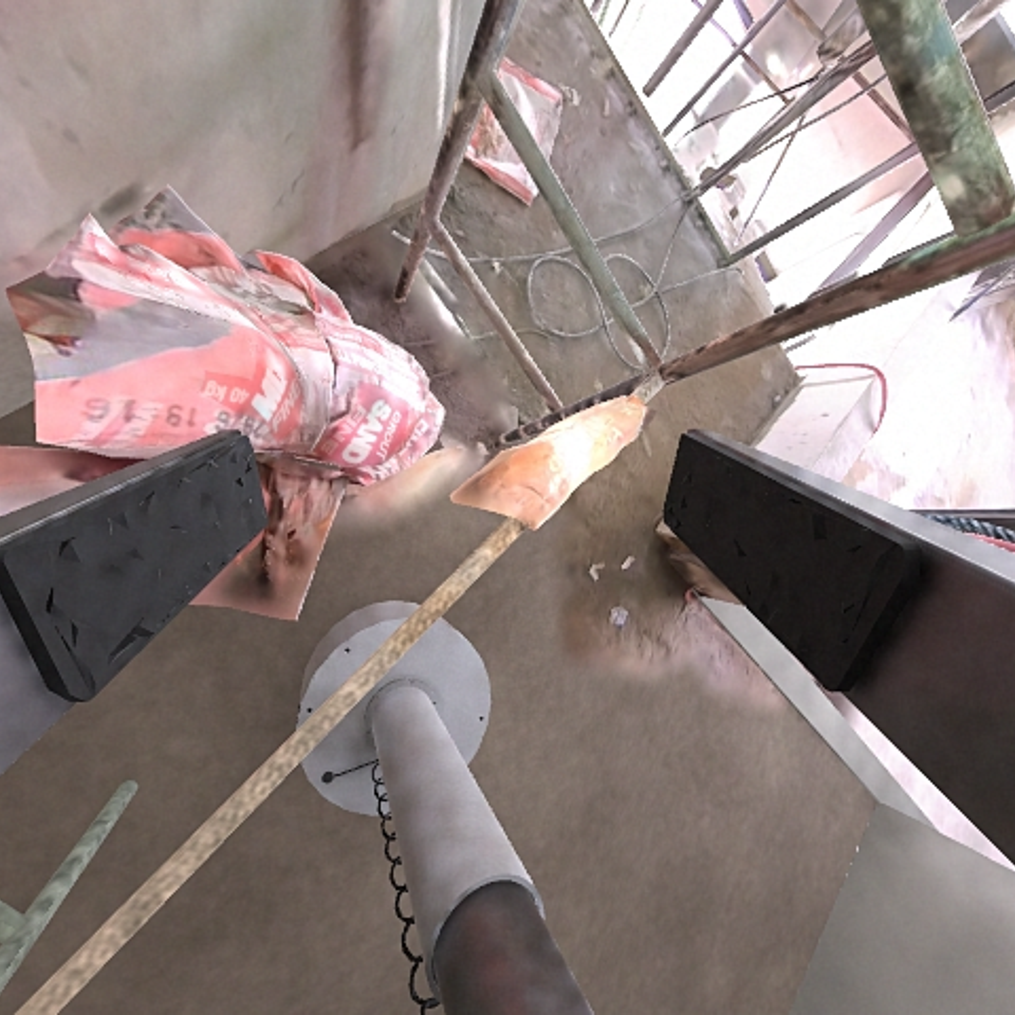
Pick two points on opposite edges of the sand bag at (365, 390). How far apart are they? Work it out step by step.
True size: about 30.2 cm
Edges: (355, 466), (373, 332)
Size in the image = sqrt((373 - 355)^2 + (466 - 332)^2) = 135 px
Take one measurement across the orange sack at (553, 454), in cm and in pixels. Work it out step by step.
True size: about 11.6 cm
Edges: (537, 435), (579, 485)
Size in the image = sqrt((579 - 537)^2 + (485 - 435)^2) = 65 px
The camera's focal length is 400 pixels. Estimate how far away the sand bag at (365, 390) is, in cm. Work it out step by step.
Depth = focal length * true size / size in the image = 400 * 30.2 / 135 = 89.5 cm
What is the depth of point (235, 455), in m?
0.083
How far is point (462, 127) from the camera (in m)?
0.733
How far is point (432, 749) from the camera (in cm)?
77.3
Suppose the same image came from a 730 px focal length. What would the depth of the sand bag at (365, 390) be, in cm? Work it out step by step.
Depth = focal length * true size / size in the image = 730 * 30.2 / 135 = 163.3 cm
